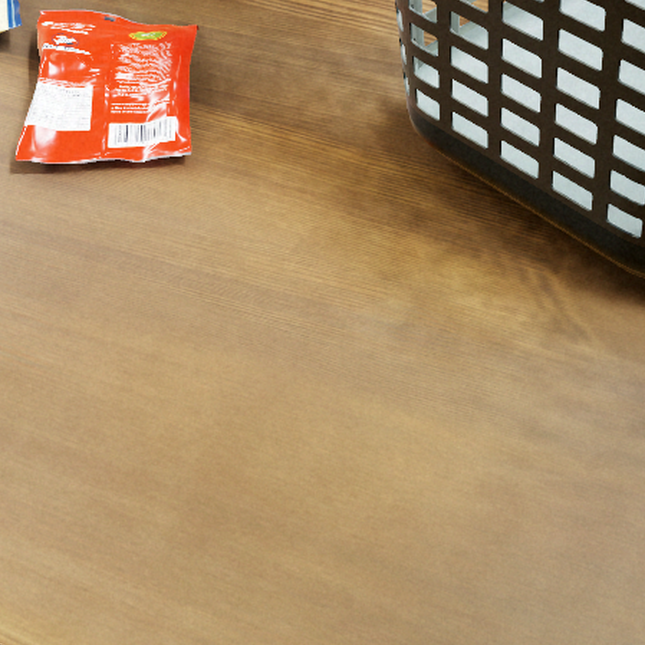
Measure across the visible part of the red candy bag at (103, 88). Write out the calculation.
Physical size: about 9.6 cm
Edges: (37, 84), (189, 95)
Size in pixels = sqrt((189 - 37)^2 + (95 - 84)^2) = 152 px
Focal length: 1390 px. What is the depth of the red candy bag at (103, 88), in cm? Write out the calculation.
Depth = focal length * physical size / size in pixels = 1390 * 9.6 / 152 = 87.8 cm
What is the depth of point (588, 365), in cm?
69.0
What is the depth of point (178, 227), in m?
0.80
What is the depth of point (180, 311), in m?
0.75
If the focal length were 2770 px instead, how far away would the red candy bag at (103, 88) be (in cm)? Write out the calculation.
Depth = focal length * physical size / size in pixels = 2770 * 9.6 / 152 = 174.9 cm
